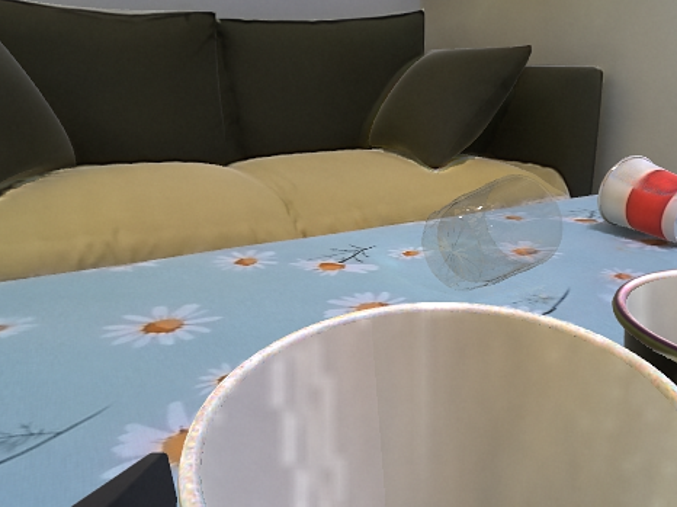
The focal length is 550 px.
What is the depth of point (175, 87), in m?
1.21
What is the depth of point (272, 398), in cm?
10.4
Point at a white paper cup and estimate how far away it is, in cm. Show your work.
Pixel: (660, 207)
Edges: (649, 235), (668, 170)
Size in pixels = √((668 − 649)² + (235 − 170)²) = 68 px
Real size ≈ 6.5 cm
Distance = focal length × real size ÷ size in pixels = 550 × 6.5 ÷ 68 = 52.6 cm
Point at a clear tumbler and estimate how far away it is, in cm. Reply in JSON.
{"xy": [477, 230], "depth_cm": 38.1}
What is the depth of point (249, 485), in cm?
9.6
